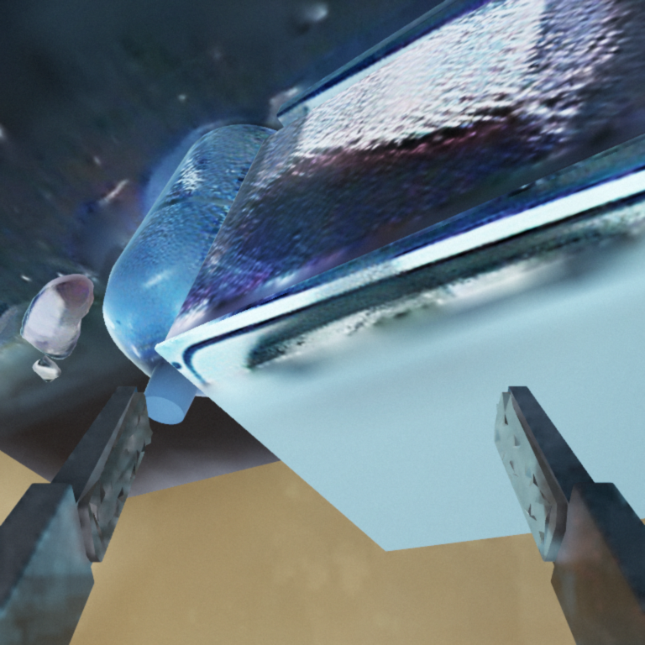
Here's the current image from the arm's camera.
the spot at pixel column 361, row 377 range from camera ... 0.532 meters
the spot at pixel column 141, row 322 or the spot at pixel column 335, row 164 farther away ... the spot at pixel column 141, row 322
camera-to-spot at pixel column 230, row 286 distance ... 0.555 meters
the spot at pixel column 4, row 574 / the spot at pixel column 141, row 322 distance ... 0.670 meters
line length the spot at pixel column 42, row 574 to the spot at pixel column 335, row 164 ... 0.550 meters
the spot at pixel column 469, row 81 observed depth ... 0.544 meters
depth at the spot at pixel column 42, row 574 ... 0.096 meters
